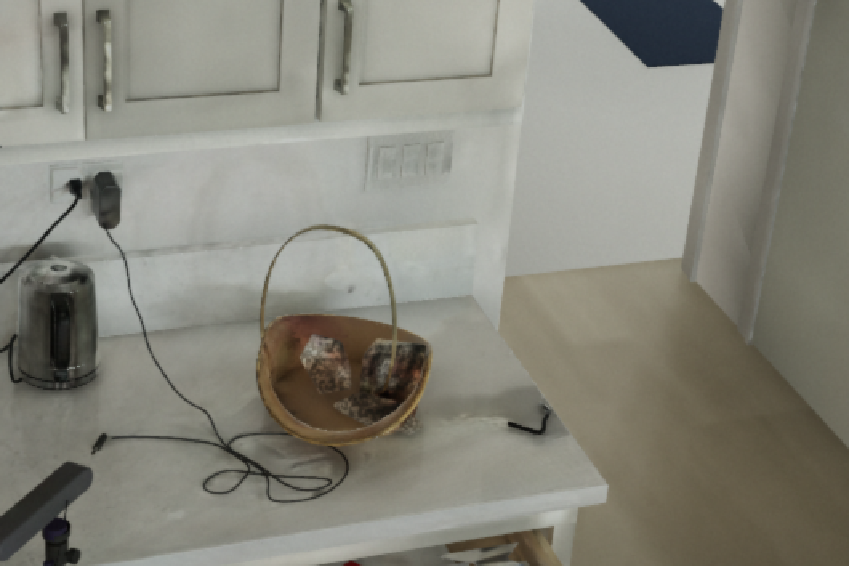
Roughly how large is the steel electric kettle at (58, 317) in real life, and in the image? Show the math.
Real span ≈ 20.5 cm
Opposite edges: (58, 258), (58, 381)
Apparent span = 381 − 258 = 123 px
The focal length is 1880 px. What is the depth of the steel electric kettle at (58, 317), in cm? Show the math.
Depth = focal length × real span / apparent span = 1880 × 20.5 / 123 = 313.3 cm
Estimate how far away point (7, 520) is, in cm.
204.0
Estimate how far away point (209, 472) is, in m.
2.985
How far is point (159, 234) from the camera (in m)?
3.272
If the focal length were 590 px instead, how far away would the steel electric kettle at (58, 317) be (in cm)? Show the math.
Depth = focal length × real span / apparent span = 590 × 20.5 / 123 = 98.3 cm
